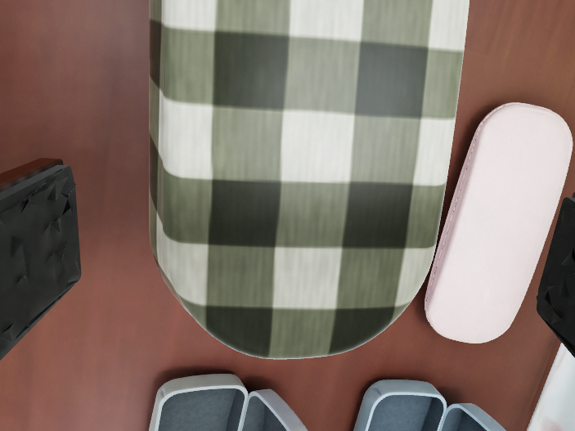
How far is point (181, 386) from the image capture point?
310mm

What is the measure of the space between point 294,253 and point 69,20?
224 millimetres

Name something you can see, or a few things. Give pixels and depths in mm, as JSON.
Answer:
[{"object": "pink glasses case", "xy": [500, 227], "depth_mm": 310}]

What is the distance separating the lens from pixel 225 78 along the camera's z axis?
0.291 ft

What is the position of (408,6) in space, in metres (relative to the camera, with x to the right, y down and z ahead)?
(0.022, -0.038, 0.090)

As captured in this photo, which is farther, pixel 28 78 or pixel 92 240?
pixel 92 240

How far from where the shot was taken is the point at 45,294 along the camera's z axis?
0.264 ft

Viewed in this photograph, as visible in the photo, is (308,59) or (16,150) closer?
(308,59)

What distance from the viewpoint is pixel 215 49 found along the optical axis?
0.088 m

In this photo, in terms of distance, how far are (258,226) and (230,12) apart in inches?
1.52

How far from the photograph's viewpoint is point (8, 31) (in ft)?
0.828

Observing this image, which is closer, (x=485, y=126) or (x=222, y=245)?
(x=222, y=245)

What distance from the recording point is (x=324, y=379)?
362 mm

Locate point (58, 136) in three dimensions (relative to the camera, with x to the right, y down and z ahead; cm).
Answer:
(-12.6, -4.3, 27.3)

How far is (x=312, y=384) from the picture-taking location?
36.1 cm

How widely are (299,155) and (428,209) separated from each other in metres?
0.029

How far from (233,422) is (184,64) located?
0.307 metres

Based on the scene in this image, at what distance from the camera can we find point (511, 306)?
0.327m
